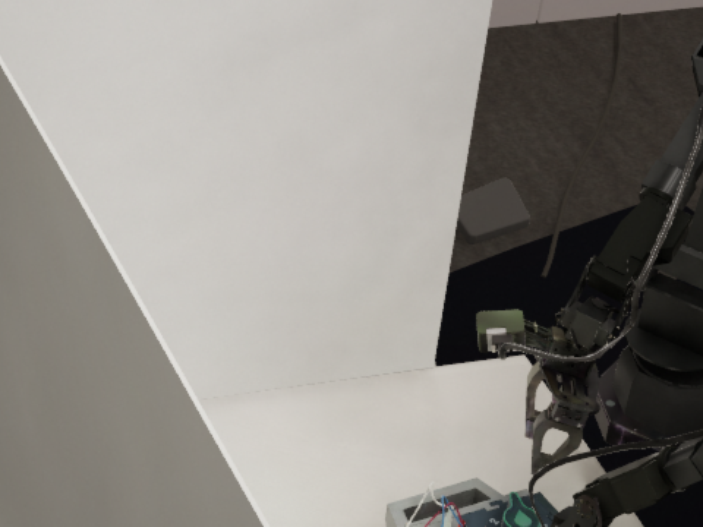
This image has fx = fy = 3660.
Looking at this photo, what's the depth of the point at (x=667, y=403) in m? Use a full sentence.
From where the picture was taken, the point at (x=667, y=403) is about 4.03 m away.
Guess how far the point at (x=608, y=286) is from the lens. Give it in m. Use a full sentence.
The camera is separated from the point at (x=608, y=286) by 3.77 m.
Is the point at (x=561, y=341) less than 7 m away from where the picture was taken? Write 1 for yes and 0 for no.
1
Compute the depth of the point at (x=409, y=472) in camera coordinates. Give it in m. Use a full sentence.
The distance between the lens and the point at (x=409, y=472) is 4.12 m.
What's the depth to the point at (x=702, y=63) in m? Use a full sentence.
The point at (x=702, y=63) sits 3.88 m from the camera.
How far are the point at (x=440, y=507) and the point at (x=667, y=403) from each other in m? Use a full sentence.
The point at (x=440, y=507) and the point at (x=667, y=403) are 0.28 m apart.
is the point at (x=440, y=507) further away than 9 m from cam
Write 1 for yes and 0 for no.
0
